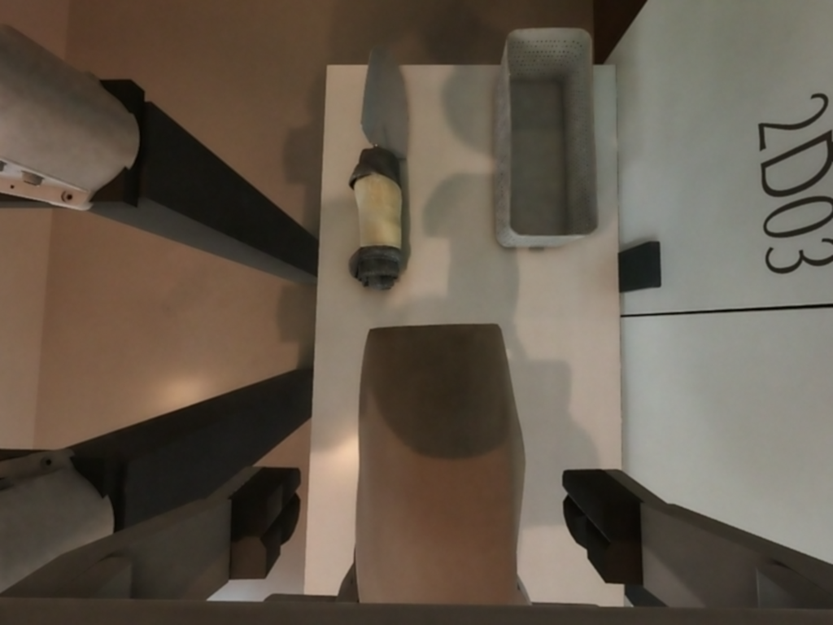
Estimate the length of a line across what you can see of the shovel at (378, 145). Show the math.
Actual size ≈ 31.5 cm
Opposite edges: (372, 288), (383, 44)
Apparent size = √((383 - 372)² + (288 - 44)²) = 244 px
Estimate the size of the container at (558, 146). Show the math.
Actual size ≈ 25.6 cm
Opposite edges: (540, 27), (548, 246)
Apparent size = √((548 - 540)² + (246 - 27)²) = 219 px
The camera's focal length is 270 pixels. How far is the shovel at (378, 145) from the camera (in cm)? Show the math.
Distance from the camera = focal length × actual size / apparent size = 270 × 31.5 / 244 = 34.9 cm
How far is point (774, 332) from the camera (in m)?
0.20
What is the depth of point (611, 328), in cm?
34.5
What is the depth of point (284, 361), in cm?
111.3
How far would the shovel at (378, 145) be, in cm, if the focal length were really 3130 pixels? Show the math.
Distance from the camera = focal length × actual size / apparent size = 3130 × 31.5 / 244 = 404.1 cm
